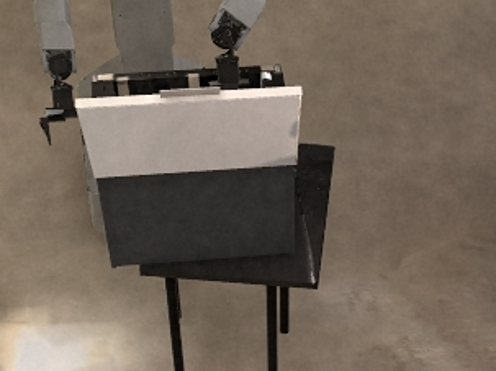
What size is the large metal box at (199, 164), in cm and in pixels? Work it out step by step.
Physical span ≈ 49.9 cm
Edges: (93, 172), (297, 157)
Span in pixels = √((297 − 93)² + (172 − 157)²) = 205 px
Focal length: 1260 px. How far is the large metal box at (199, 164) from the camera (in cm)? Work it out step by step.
Depth = focal length × physical span / span in pixels = 1260 × 49.9 / 205 = 306.7 cm
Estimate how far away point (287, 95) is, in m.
2.833
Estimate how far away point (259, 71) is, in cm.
338.2
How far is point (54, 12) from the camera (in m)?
3.658
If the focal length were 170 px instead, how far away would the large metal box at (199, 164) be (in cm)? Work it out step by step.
Depth = focal length × physical span / span in pixels = 170 × 49.9 / 205 = 41.4 cm
